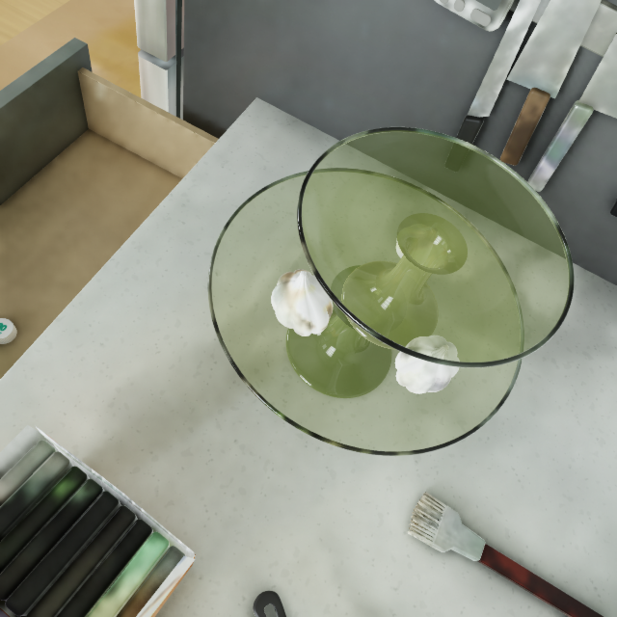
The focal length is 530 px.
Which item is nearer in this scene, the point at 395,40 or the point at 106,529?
the point at 106,529

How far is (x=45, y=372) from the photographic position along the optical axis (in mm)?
484

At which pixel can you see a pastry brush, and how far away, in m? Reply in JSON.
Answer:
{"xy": [455, 537], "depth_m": 0.480}

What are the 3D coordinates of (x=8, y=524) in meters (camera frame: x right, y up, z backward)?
(-0.184, -0.132, -0.323)

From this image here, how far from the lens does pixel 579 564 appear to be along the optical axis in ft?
1.646

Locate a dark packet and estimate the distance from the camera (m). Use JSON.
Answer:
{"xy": [31, 585], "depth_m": 0.310}

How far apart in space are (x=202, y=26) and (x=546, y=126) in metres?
0.437

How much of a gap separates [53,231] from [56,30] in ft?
5.406

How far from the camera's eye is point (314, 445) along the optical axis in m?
0.503

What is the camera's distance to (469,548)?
47.7 cm

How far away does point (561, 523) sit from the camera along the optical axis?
1.699 ft

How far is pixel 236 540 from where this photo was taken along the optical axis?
44.9 centimetres

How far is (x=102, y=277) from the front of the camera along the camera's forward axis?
542mm

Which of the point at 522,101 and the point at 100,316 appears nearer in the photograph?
the point at 100,316

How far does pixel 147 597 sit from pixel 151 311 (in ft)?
0.921

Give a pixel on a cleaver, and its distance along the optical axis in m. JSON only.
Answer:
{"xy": [603, 74], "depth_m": 0.501}

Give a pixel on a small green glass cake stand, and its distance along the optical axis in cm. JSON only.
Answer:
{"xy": [479, 298], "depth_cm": 37.1}

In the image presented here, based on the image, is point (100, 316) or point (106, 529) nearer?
point (106, 529)

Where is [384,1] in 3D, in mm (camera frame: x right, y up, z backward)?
(79, 321, -551)

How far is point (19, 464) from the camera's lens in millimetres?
342

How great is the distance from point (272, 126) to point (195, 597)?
1.802ft
